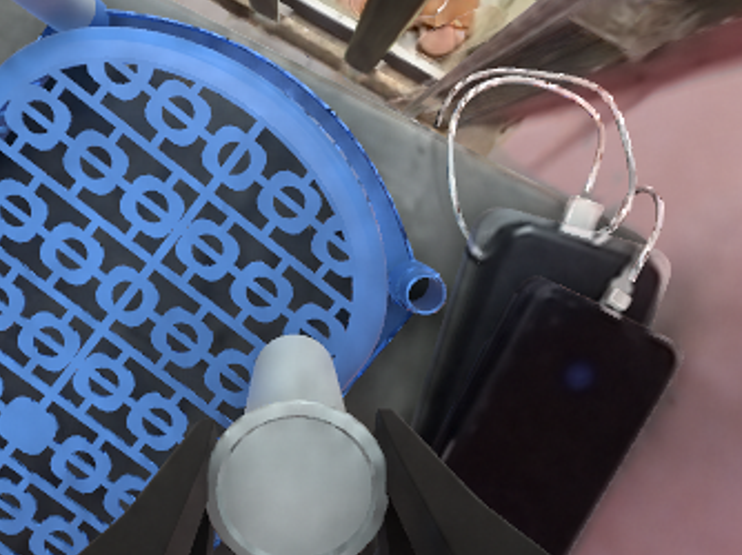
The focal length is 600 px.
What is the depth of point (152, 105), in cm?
21.3
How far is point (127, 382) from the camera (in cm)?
22.7
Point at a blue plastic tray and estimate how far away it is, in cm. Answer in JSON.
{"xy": [323, 140], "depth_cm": 21.8}
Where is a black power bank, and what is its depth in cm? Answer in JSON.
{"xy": [536, 240], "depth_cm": 26.4}
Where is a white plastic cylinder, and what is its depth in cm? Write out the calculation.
Position in the image: (292, 498)
Edge pixels: (230, 426), (388, 503)
Size in pixels = √((388 - 230)² + (503 - 426)²) = 176 px
True size ≈ 2.9 cm
Depth = focal length × true size / size in pixels = 600 × 2.9 / 176 = 9.9 cm
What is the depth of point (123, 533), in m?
0.073
